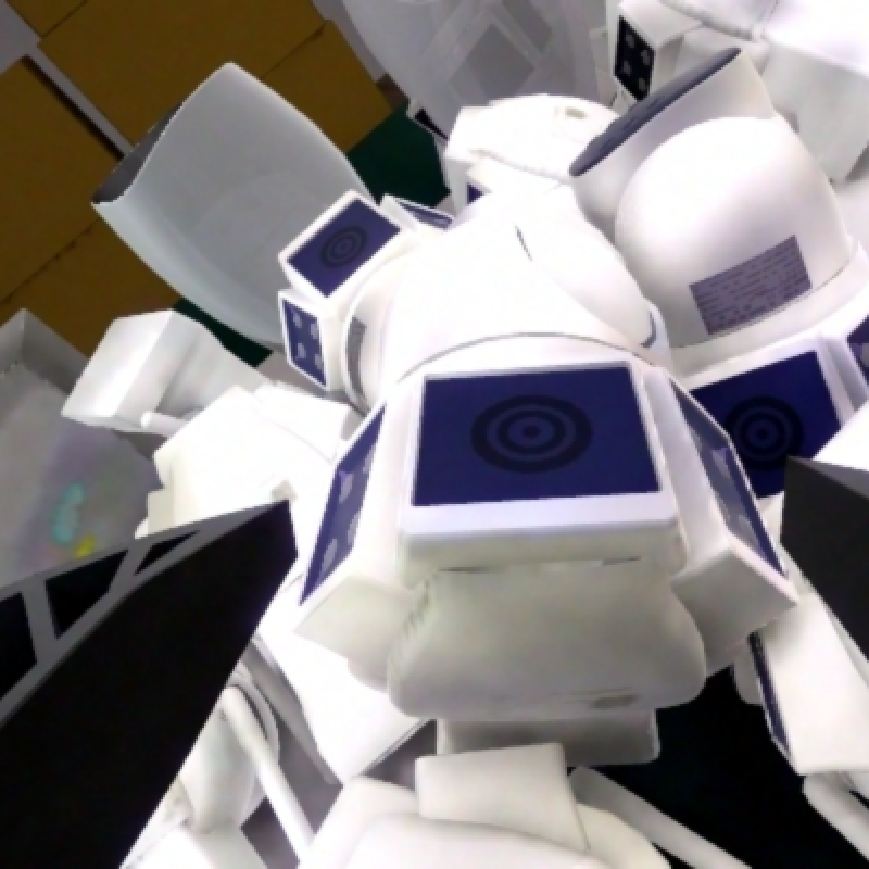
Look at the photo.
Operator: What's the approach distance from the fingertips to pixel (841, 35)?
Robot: Something like 0.353 m.
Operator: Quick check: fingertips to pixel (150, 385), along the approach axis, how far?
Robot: Pixel (150, 385) is 0.283 m ahead.
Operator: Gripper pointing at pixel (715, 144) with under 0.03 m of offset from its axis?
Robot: no
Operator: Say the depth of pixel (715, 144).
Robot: Roughly 0.237 m.
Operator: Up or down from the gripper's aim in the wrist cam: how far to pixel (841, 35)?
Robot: 0.108 m up in the tool frame.
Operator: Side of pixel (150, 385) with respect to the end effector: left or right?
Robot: Confirmed: left.
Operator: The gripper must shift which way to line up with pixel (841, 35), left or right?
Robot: Hmm, right.
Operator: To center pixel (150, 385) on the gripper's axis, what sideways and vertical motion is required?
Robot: Go 0.196 m left and 0.069 m down.
